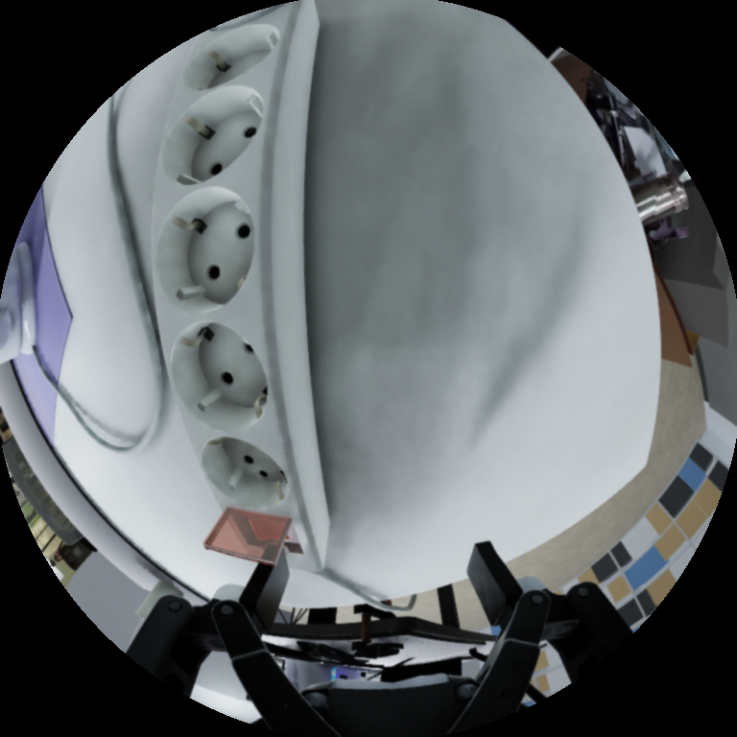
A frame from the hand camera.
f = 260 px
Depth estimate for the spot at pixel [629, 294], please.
I'd estimate 9.6 centimetres.
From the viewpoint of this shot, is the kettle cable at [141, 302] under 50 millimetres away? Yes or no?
no
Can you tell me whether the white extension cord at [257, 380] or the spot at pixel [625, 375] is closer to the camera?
It looks like the white extension cord at [257, 380] is nearer.
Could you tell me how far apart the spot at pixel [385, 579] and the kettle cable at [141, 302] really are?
Approximately 29.3 centimetres.
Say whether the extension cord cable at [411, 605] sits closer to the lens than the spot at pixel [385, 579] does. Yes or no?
no
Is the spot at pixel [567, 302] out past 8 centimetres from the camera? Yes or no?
yes
